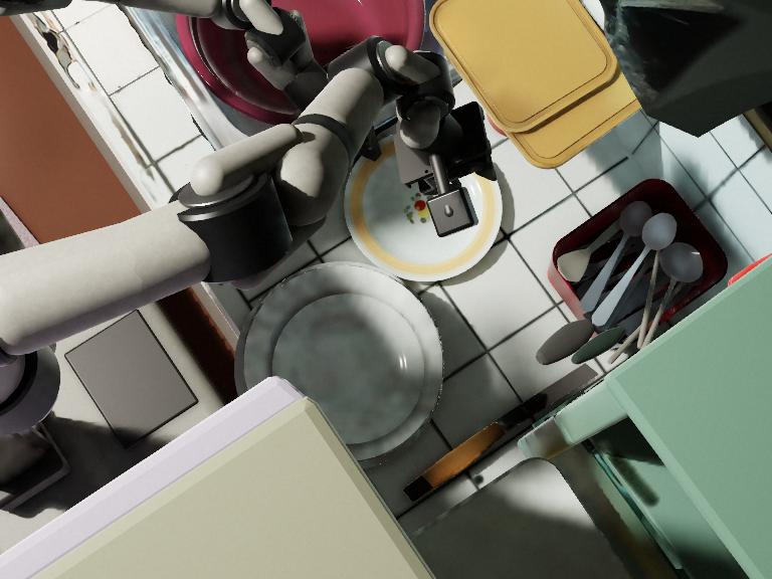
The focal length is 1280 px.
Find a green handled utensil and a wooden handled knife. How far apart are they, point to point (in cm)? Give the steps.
Green handled utensil: at (623, 329), depth ≈ 155.3 cm
Wooden handled knife: at (438, 471), depth ≈ 155.4 cm
Gap across the image ≈ 28.3 cm
Depth gap = 155.4 - 155.3 = 0.1 cm
Total distance = sqrt(gap across the image^2 + depth gap^2) = sqrt(28.3^2 + 0.1^2) = 28.3 cm
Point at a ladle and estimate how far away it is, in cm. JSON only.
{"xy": [686, 264], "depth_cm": 163.8}
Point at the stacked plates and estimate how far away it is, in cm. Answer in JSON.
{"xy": [340, 275], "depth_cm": 155.4}
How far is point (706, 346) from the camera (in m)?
1.096
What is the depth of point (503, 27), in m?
1.559
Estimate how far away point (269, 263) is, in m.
1.011
